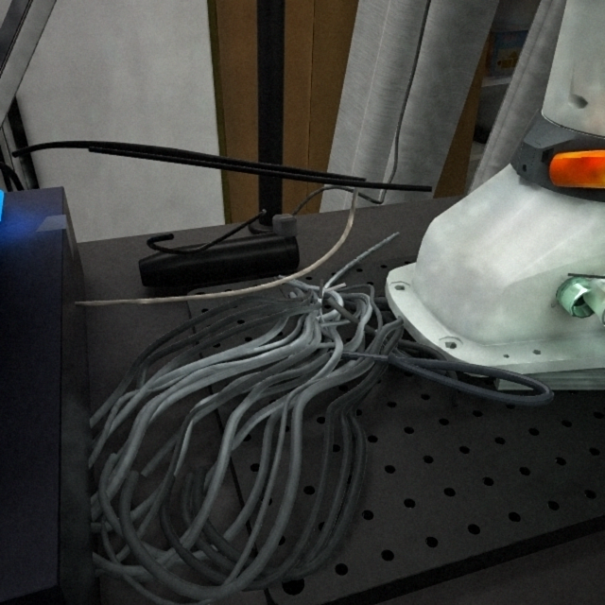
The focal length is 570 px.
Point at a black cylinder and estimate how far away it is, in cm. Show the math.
Pixel: (280, 251)
Edge pixels: (139, 265), (296, 240)
Size in pixels = sqrt((296 - 139)**2 + (265 - 240)**2) = 159 px
Real size ~ 14.8 cm
Distance = focal length * real size / size in pixels = 570 * 14.8 / 159 = 53.1 cm
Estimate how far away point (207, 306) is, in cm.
48.9
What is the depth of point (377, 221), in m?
0.676
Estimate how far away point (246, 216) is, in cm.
190.3
